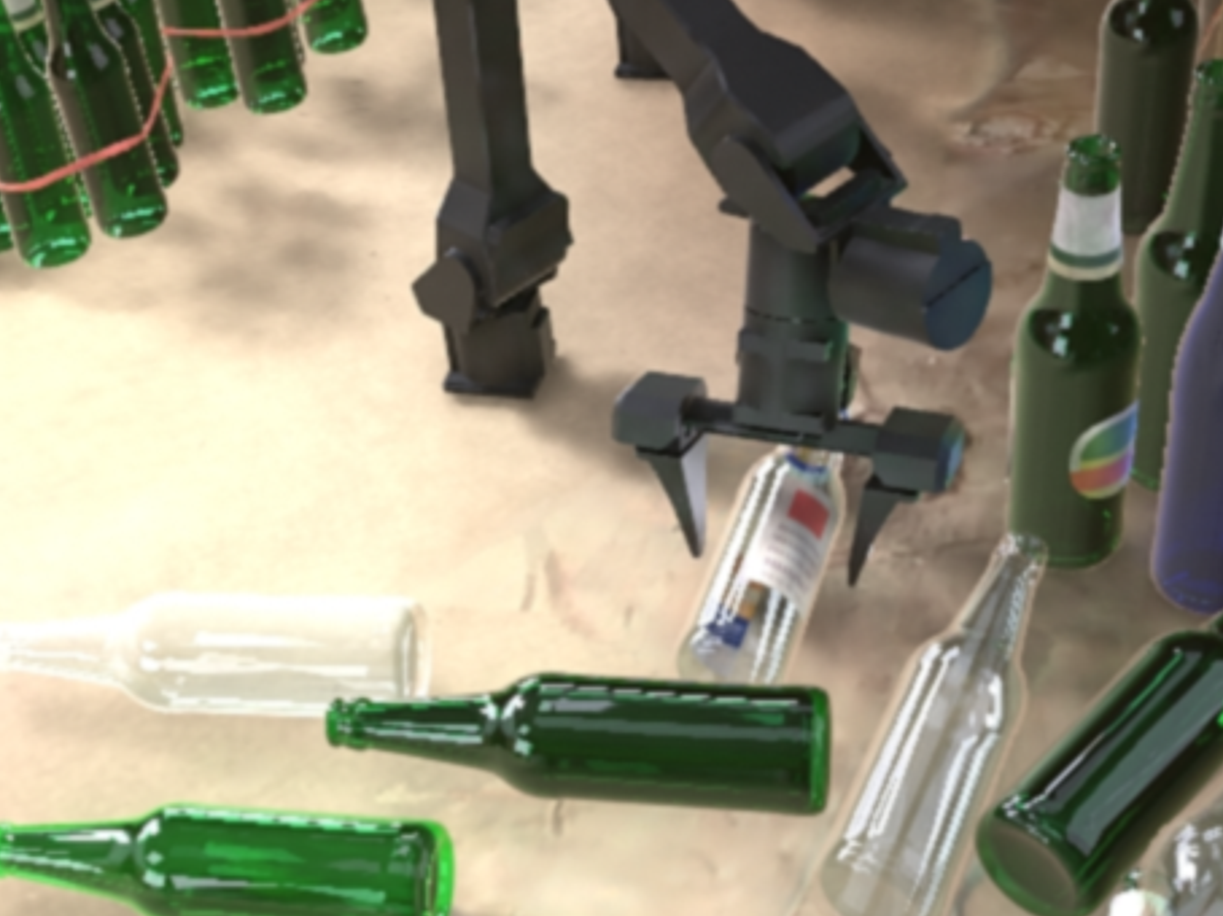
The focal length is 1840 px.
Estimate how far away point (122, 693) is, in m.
1.075
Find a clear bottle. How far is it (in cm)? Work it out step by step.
Location: (938, 728)
Opposite edges: (884, 715), (1004, 761)
Span in pixels = sqrt((1004 - 884)^2 + (761 - 715)^2) = 129 px
True span ≈ 6.1 cm
Depth = focal length * true span / span in pixels = 1840 * 6.1 / 129 = 87.0 cm
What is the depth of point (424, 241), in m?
1.433
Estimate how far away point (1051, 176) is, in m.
1.388
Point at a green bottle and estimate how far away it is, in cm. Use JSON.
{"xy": [214, 866], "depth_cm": 89.1}
